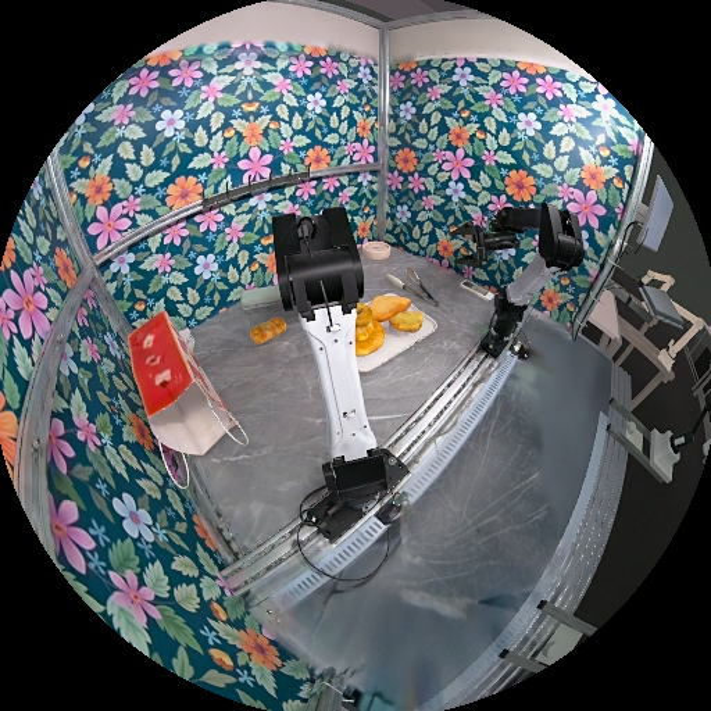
Is the spot at 282,628 out past 10 centimetres from the camera? yes
Which is farther from the spot the photo was taken from, the yellow fake bread at 411,320 or the green case at 254,297? the green case
What's the range from the camera to the spot at 482,414 (centimeters)? 53 centimetres
Distance from camera to the spot at 267,214: does it exceed 100 centimetres? no
At what distance from the camera does the spot at 374,292 appear (centimeters)? 86 centimetres
How far is the spot at 406,557 from where the picture was taken (centimeters)? 34 centimetres
